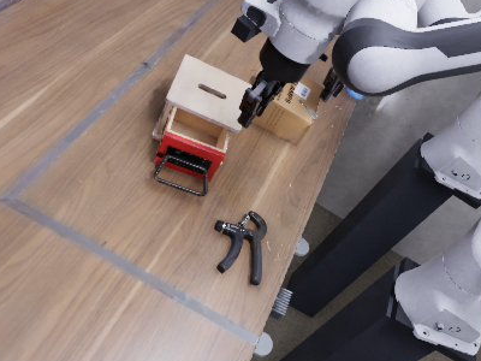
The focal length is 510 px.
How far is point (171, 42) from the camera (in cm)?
120.9
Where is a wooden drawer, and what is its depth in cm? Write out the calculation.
Location: (185, 146)
Edges: (161, 142), (219, 165)
Size in the image = √((219 - 161)² + (165 - 142)²) = 62 px
Actual size ≈ 11.4 cm
Distance from the camera = focal length · actual size / size in the image = 510 · 11.4 / 62 = 93.8 cm
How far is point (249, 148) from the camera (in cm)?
112.9
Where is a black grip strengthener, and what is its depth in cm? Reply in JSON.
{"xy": [245, 234], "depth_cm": 96.2}
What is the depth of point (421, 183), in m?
1.433
